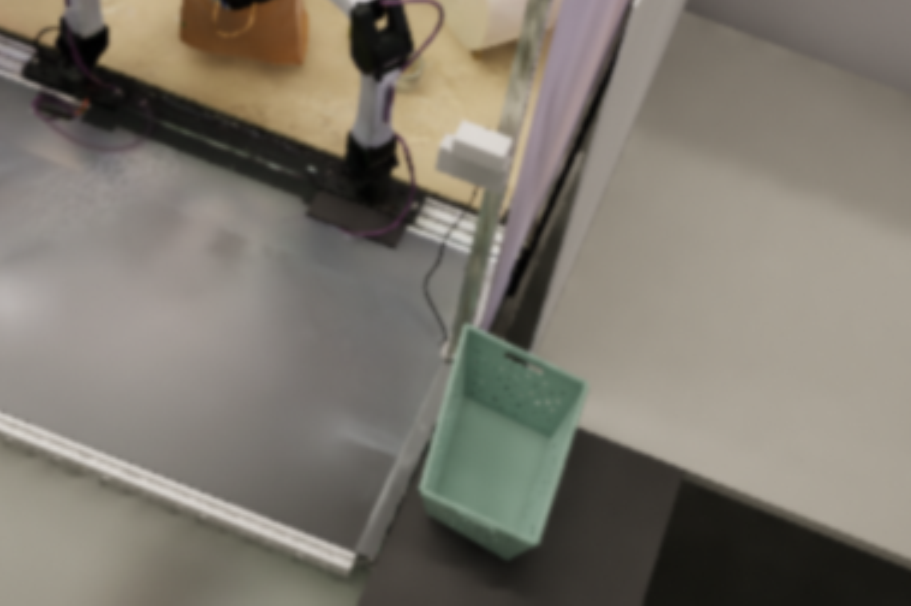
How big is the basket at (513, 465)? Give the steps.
True span ≈ 31.2 cm
Edge pixels: (468, 535), (528, 351)
Apparent span = √((528 − 468)² + (535 − 351)²) = 194 px
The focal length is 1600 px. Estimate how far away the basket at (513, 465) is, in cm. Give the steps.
Distance = focal length × true span / apparent span = 1600 × 31.2 / 194 = 257.3 cm
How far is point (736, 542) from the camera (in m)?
3.55
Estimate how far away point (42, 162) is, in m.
2.94
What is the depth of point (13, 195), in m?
2.88
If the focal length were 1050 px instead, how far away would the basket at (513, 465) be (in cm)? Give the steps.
Distance = focal length × true span / apparent span = 1050 × 31.2 / 194 = 168.9 cm
